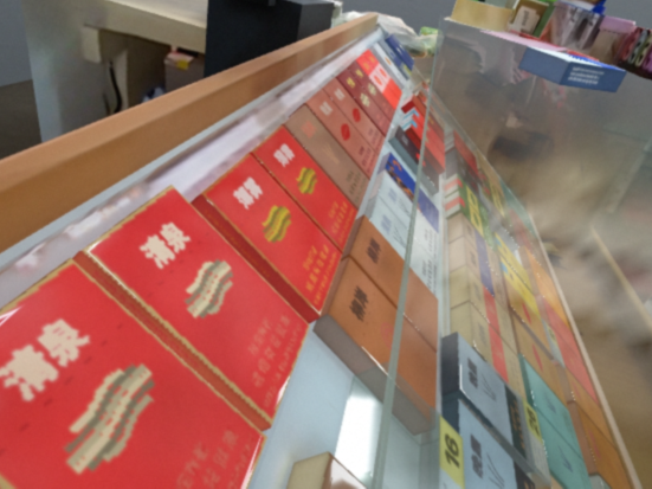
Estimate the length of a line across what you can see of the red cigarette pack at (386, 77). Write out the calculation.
Physical size ~ 8.2 cm
Edges: (365, 51), (401, 96)
Apparent size = sqrt((401 - 365)**2 + (96 - 51)**2) = 58 px
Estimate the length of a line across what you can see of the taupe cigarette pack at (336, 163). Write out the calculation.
Physical size ~ 8.1 cm
Edges: (293, 114), (364, 195)
Apparent size = sqrt((364 - 293)**2 + (195 - 114)**2) = 108 px
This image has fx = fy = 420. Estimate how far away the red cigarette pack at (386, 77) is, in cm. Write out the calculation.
Distance = focal length * physical size / apparent size = 420 * 8.2 / 58 = 59.4 cm
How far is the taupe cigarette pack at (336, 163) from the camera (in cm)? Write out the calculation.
Distance = focal length * physical size / apparent size = 420 * 8.1 / 108 = 31.5 cm
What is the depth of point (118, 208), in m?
0.17
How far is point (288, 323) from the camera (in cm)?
19.1
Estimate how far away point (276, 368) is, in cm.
17.1
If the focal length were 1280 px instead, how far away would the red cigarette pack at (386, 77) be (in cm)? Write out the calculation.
Distance = focal length * physical size / apparent size = 1280 * 8.2 / 58 = 181.0 cm
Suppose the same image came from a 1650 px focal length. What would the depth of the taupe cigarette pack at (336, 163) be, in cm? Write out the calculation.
Distance = focal length * physical size / apparent size = 1650 * 8.1 / 108 = 123.8 cm
